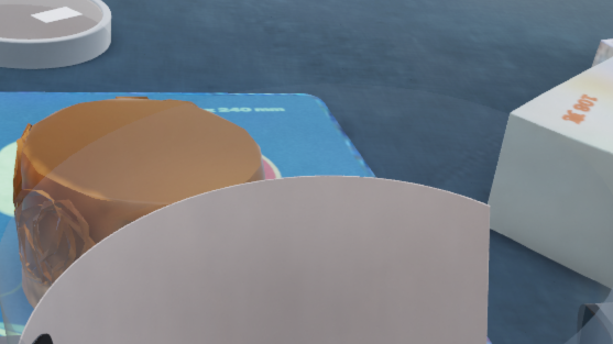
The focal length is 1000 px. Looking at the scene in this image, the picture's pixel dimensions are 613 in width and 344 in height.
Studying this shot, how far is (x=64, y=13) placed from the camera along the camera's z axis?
1.560ft

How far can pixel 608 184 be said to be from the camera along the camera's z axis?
1.111 ft

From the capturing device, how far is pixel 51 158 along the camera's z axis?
0.274 metres

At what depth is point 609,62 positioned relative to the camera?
417 mm

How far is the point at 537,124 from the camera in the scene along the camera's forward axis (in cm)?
34.9

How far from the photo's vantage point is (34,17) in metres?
0.467
